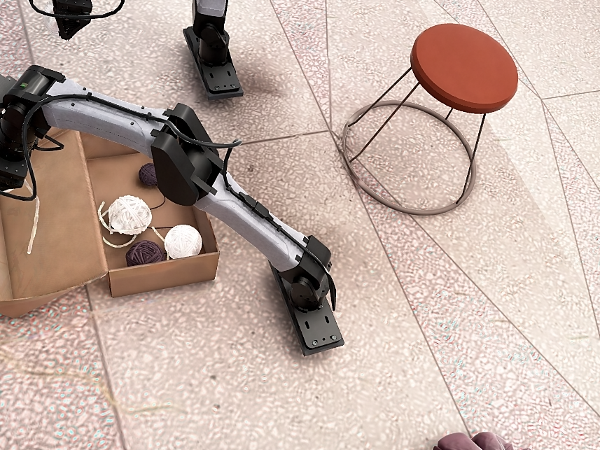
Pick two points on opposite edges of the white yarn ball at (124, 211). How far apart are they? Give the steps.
Real size ≈ 7.5 cm
Endpoints: (114, 201), (143, 230)
Apparent size = √((143 − 114)² + (230 − 201)²) = 41 px
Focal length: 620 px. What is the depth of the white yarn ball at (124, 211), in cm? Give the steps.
Depth = focal length × real size / apparent size = 620 × 7.5 / 41 = 113.4 cm
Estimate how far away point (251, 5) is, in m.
1.602
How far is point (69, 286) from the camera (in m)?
1.073
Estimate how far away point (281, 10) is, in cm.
162.0
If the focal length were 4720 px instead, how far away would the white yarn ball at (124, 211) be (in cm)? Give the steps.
Depth = focal length × real size / apparent size = 4720 × 7.5 / 41 = 863.4 cm
